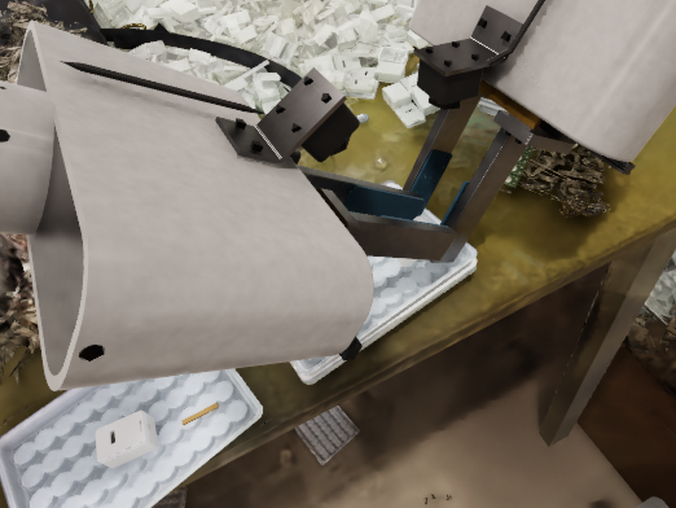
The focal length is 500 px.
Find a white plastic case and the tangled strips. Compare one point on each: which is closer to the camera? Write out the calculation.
White plastic case: pixel (128, 432), depth: about 26.8 cm
Tangled strips: pixel (525, 157), depth: about 36.3 cm
Depths: 26.8 < 36.3
Closer: white plastic case
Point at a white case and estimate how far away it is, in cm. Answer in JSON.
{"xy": [404, 99], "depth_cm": 43.4}
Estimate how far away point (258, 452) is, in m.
0.974
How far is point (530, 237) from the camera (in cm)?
33.9
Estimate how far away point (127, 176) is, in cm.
13.5
